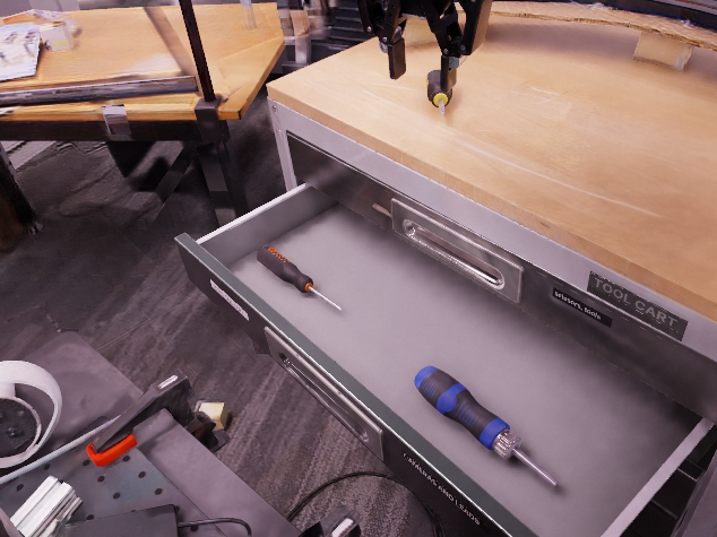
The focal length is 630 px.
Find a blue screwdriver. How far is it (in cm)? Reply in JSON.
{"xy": [487, 429], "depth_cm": 63.4}
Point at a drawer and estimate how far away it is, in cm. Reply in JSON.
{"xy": [441, 237], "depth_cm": 73.2}
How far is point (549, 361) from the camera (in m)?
0.731
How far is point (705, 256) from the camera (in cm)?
53.6
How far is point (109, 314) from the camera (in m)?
1.861
